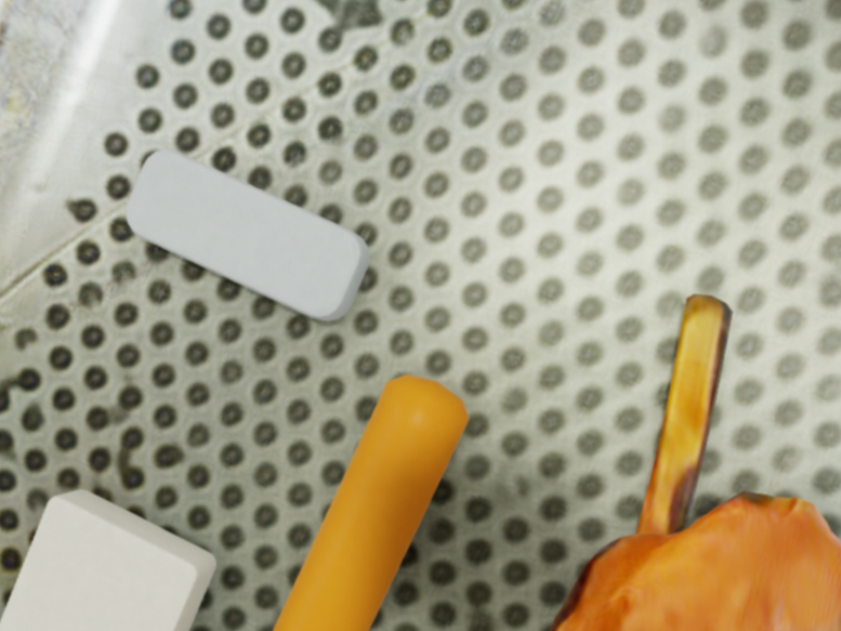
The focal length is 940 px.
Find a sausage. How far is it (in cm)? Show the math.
Pixel: (359, 518)
Edges: (308, 552), (388, 590)
Size in pixels = √((388 - 308)² + (590 - 552)²) = 89 px
True size ≈ 2.0 cm
Distance from the camera = focal length · true size / size in pixels = 940 · 2.0 / 89 = 21.1 cm
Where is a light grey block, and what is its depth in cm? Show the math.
Pixel: (258, 222)
Edges: (135, 184), (359, 286)
Size in pixels = √((359 - 135)² + (286 - 184)²) = 246 px
True size ≈ 5.9 cm
Distance from the camera = focal length · true size / size in pixels = 940 · 5.9 / 246 = 22.5 cm
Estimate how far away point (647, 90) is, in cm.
21.0
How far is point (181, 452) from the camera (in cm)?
23.6
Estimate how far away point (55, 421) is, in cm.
24.0
